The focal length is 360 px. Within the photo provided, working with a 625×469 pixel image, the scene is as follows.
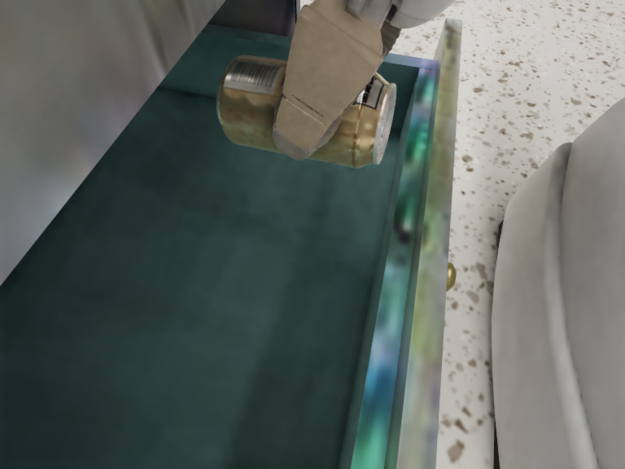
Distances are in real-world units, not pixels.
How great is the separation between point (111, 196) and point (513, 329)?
451mm

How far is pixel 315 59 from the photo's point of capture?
189mm

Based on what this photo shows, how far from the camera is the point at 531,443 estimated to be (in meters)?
0.306

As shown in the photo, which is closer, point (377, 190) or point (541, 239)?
point (541, 239)

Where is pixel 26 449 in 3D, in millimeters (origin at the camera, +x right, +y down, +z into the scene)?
(-219, 164, 278)

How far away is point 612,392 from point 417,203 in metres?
0.182

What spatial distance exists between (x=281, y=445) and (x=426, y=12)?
0.299 metres

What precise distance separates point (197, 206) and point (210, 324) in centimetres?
13.6

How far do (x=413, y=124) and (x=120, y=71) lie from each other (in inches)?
10.37

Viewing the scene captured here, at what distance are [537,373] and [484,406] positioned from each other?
0.113 meters

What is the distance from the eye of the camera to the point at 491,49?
75.6cm

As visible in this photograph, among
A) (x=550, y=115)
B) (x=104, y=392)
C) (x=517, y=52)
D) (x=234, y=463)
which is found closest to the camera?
(x=234, y=463)

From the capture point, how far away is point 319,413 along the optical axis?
0.960ft

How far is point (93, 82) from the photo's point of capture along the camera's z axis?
134mm

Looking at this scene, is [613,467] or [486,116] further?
[486,116]

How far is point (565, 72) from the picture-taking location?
2.356ft

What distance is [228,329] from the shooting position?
0.328 m

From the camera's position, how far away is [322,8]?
6.84 inches

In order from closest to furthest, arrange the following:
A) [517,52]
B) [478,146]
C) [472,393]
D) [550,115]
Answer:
[472,393]
[478,146]
[550,115]
[517,52]

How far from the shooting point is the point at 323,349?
31.9cm

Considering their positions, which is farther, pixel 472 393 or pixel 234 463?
pixel 472 393

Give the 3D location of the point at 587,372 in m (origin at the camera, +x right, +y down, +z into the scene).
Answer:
(0.203, 0.102, 0.267)

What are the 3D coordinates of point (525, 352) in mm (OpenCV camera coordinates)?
(197, 109, 336)
